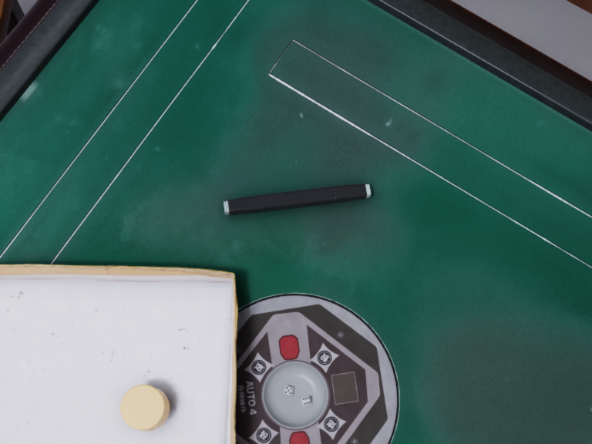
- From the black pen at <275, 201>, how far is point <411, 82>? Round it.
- 20 cm
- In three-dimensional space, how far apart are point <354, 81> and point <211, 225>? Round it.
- 22 cm
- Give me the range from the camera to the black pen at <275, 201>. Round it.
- 82 cm
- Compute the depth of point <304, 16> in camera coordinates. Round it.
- 90 cm
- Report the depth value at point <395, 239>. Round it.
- 83 cm
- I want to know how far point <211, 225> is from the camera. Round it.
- 83 cm
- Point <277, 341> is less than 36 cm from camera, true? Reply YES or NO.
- NO
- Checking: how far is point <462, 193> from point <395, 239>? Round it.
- 9 cm
